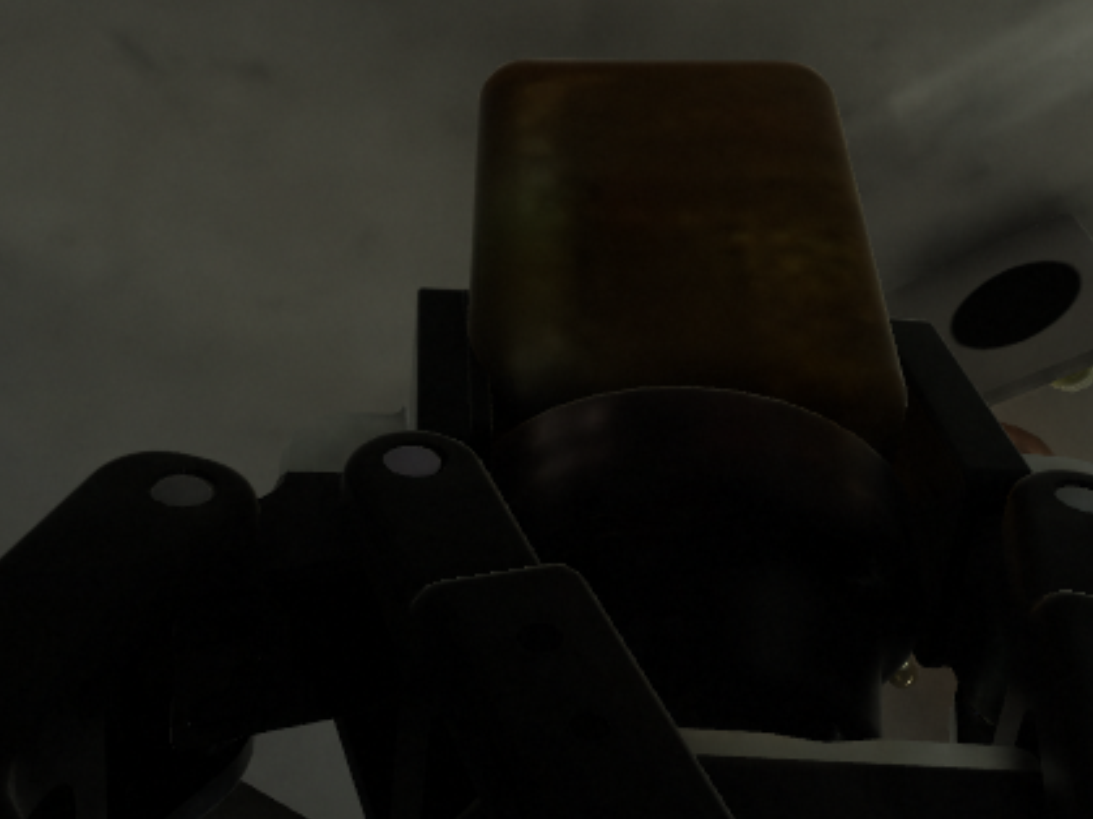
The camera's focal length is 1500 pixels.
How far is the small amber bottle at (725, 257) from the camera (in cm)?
15.6
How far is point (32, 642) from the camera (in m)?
0.098
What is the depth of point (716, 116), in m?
0.168
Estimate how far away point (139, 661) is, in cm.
11.7
